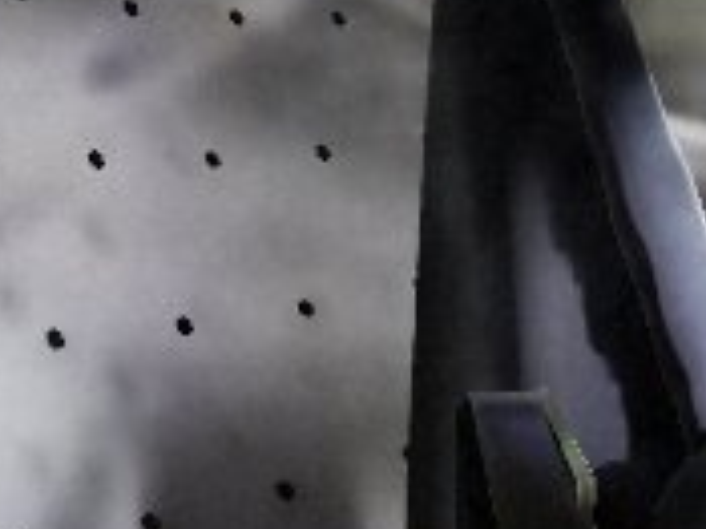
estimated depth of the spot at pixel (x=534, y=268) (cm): 18.2
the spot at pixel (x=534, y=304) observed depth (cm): 17.9
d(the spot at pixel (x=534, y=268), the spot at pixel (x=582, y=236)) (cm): 0.8
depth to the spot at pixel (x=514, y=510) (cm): 14.8
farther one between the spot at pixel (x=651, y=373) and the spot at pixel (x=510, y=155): spot at pixel (x=510, y=155)
